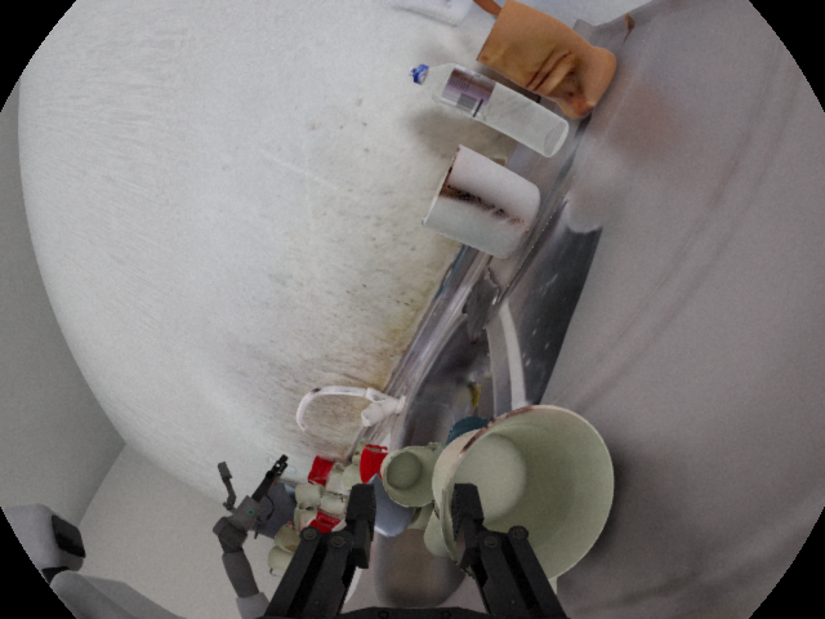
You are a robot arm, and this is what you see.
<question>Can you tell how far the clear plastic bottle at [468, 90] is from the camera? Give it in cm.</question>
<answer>about 32.6 centimeters</answer>
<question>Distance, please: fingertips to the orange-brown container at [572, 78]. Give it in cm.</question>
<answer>about 41.7 centimeters</answer>
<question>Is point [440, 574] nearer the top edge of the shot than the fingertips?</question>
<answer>no</answer>
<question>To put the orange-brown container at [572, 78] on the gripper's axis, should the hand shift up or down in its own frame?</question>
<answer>up</answer>
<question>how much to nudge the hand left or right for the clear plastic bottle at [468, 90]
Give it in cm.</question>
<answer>7.0 centimeters to the right</answer>
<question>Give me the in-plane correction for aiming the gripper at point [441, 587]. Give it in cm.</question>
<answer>4.3 centimeters to the right / 39.8 centimeters down</answer>
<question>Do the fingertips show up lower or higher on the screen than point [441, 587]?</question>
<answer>higher</answer>
